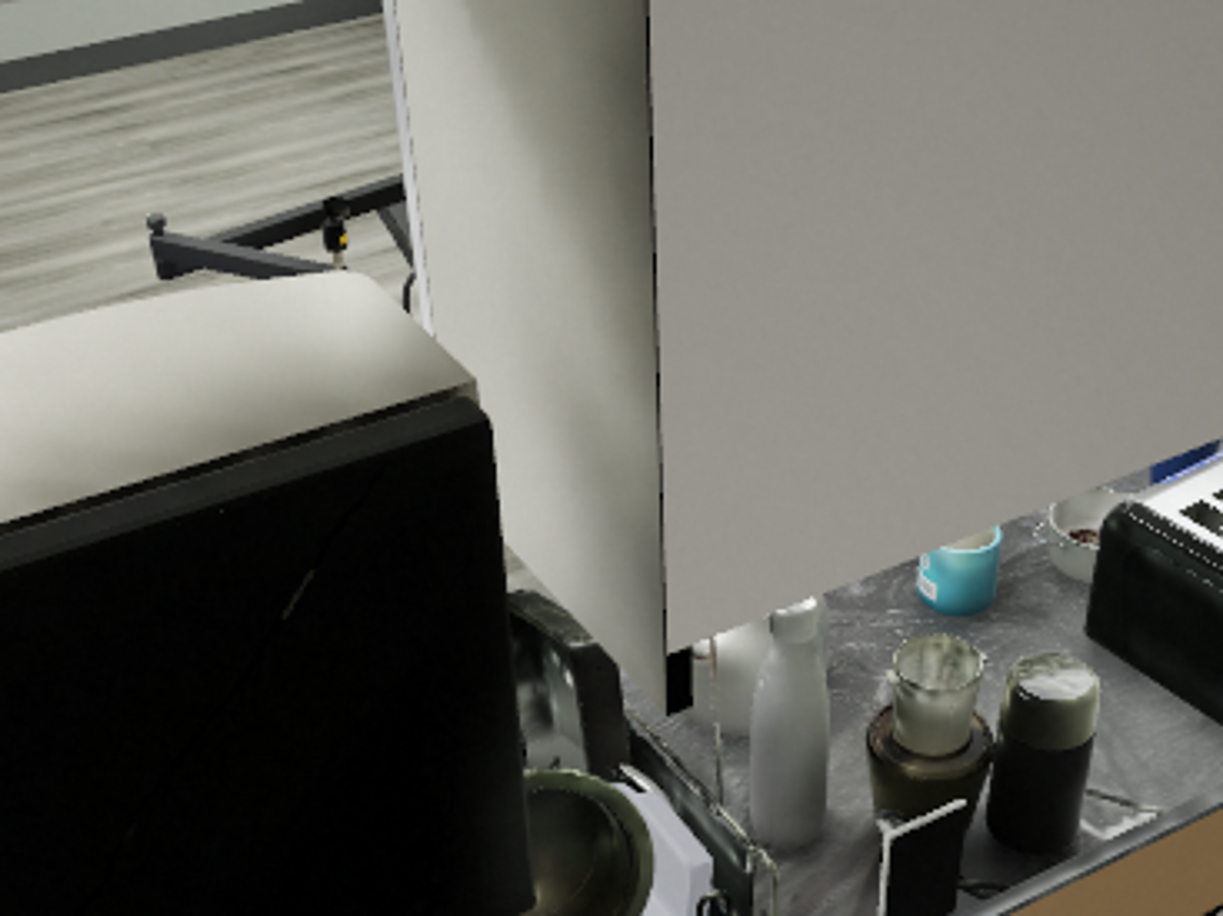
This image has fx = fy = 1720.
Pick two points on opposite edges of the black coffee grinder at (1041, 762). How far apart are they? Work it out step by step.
Physical size: about 18.8 cm
Edge pixels: (1029, 852), (1056, 653)
Size in the image = sqrt((1056 - 1029)^2 + (852 - 653)^2) = 201 px
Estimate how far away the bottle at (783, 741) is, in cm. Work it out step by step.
Physical size: about 6.9 cm
Edge pixels: (750, 741), (829, 741)
Size in the image = 829 - 750 = 79 px
Depth = focal length * physical size / size in the image = 1720 * 6.9 / 79 = 150.2 cm
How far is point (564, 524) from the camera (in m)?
1.076
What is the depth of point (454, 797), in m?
0.986
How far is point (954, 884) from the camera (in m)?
1.304
